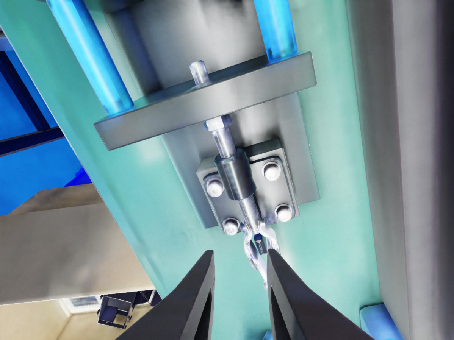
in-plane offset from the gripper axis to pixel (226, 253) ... Left by 1.4 cm, down by 10.8 cm
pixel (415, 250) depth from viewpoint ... 19.3 cm
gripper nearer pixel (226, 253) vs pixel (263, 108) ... Pixel (263, 108)
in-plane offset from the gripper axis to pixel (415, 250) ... Right by 12.4 cm, down by 5.0 cm
